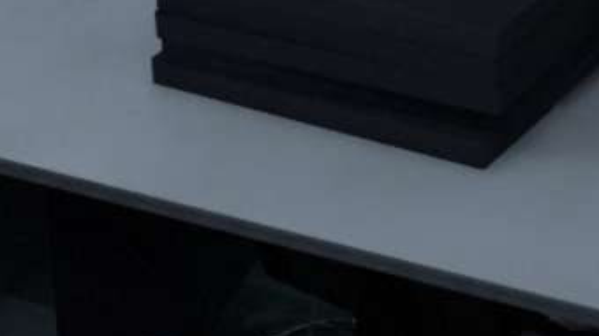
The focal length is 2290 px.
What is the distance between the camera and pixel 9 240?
10.309 ft

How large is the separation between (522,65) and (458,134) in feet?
0.309

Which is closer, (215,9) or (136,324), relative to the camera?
(215,9)

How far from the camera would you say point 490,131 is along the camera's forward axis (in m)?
2.314

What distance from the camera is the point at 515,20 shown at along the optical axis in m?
2.270

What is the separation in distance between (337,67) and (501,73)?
0.612 ft

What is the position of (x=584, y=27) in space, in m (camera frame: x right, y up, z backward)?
(0.301, 0.149, -2.422)

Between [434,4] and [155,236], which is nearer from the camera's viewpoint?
[434,4]

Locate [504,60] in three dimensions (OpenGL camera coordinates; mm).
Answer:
(204, 107, -2267)

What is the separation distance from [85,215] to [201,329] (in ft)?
0.780

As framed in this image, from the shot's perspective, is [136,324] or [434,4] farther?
[136,324]

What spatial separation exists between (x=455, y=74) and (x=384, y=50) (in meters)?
0.082

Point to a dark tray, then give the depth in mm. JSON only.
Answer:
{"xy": [351, 41], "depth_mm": 2340}

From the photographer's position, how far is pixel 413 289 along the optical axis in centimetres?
274.1

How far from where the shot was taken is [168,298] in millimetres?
2922

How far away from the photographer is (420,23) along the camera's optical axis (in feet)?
7.499

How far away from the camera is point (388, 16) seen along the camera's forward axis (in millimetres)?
2303

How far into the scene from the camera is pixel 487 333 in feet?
8.842
